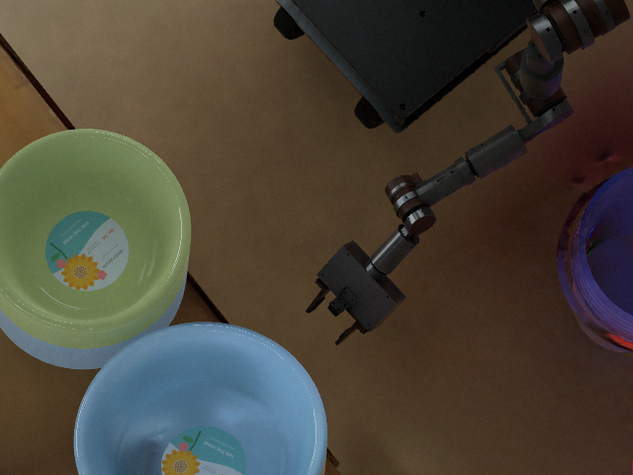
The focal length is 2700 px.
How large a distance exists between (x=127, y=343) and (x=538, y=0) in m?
0.889

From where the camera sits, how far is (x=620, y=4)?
4.447 meters

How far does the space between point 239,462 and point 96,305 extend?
355 mm

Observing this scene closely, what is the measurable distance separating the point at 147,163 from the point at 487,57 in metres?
1.119

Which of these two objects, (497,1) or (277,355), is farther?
(497,1)

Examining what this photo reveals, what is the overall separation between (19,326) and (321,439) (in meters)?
0.538

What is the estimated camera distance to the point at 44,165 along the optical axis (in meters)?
4.473

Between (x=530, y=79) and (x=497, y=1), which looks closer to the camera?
(x=530, y=79)

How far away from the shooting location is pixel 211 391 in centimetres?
452.5

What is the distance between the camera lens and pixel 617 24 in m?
4.471

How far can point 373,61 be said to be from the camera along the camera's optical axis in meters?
5.232

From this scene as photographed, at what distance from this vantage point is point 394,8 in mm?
5263

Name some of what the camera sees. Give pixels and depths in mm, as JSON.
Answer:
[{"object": "bowl", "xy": [76, 196], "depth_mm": 4545}]

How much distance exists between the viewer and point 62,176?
4523 millimetres

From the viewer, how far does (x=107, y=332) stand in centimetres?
436.8

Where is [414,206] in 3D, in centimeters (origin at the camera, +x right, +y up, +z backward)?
(17.5, 5.5, -480.2)

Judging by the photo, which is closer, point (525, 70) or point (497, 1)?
point (525, 70)

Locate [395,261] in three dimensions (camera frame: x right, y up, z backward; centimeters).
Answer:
(14.1, -4.4, -484.3)
